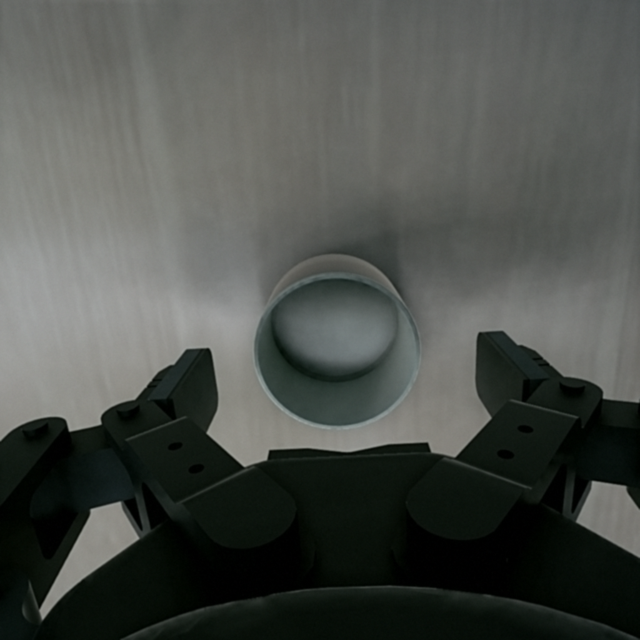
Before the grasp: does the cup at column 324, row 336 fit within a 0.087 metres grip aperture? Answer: Yes.
